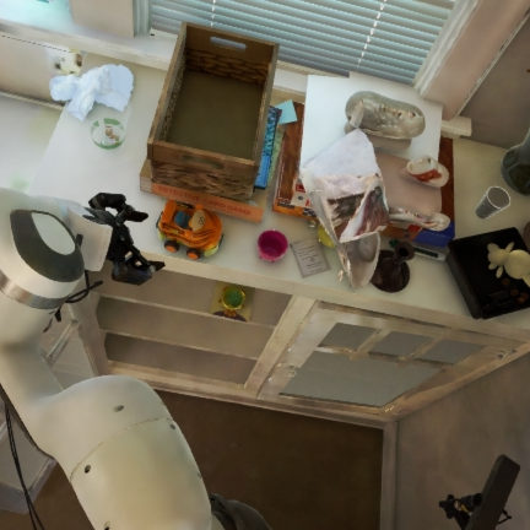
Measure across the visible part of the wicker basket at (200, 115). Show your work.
Real size ≈ 19.3 cm
Edges: (159, 100), (267, 121)
Apparent size = √((267 − 159)² + (121 − 100)²) = 110 px
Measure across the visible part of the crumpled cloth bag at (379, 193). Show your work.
Real size ≈ 24.4 cm
Edges: (325, 229), (434, 159)
Apparent size = √((434 − 325)² + (229 − 159)²) = 130 px
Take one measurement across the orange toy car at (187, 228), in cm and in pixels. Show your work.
Real size ≈ 12.5 cm
Edges: (158, 219), (222, 240)
Apparent size = √((222 − 158)² + (240 − 219)²) = 67 px
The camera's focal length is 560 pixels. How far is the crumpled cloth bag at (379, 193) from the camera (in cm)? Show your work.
Distance from the camera = focal length × real size ÷ apparent size = 560 × 24.4 ÷ 130 = 105.1 cm
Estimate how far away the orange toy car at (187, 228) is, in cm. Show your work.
Distance from the camera = focal length × real size ÷ apparent size = 560 × 12.5 ÷ 67 = 104.5 cm
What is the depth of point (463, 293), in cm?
112.2
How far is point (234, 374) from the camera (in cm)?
195.5
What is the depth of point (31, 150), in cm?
133.5
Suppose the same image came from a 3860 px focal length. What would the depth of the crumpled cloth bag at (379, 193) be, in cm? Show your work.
Distance from the camera = focal length × real size ÷ apparent size = 3860 × 24.4 ÷ 130 = 724.5 cm
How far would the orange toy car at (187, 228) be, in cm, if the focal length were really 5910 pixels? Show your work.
Distance from the camera = focal length × real size ÷ apparent size = 5910 × 12.5 ÷ 67 = 1102.6 cm
